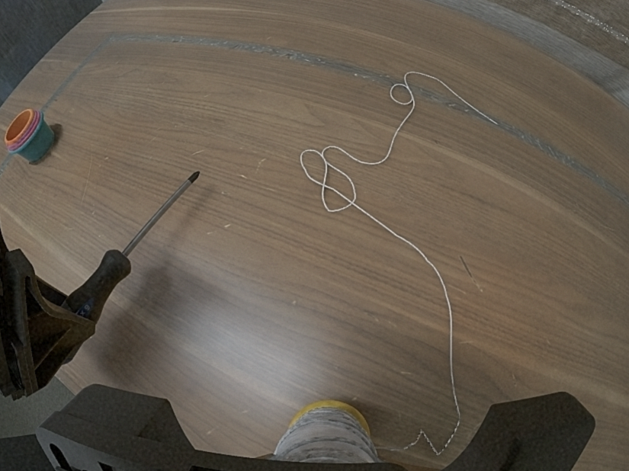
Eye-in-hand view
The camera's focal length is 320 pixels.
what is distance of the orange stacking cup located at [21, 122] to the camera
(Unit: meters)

0.312 meters

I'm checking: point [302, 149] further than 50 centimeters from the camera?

no

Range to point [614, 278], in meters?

0.256 meters

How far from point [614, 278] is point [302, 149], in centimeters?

38.7 centimeters

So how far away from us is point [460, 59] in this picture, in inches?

14.8 inches

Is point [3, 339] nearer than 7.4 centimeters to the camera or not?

no

